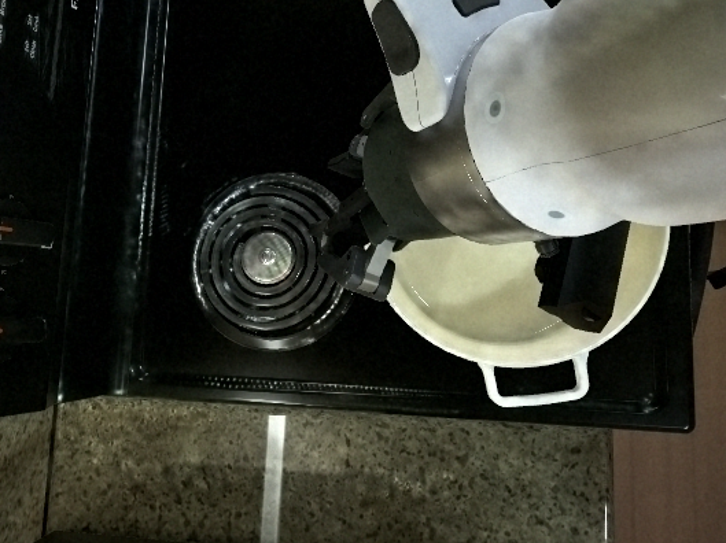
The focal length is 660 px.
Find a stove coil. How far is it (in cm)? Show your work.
Location: (258, 255)
Edge pixels: (256, 186), (272, 330)
Size in the image = √((272 - 256)² + (330 - 186)²) = 145 px
Actual size ≈ 15.0 cm
Distance = focal length · actual size / size in the image = 660 · 15.0 / 145 = 68.3 cm
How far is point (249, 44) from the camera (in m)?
0.73
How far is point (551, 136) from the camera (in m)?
0.20
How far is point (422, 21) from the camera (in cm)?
25.7
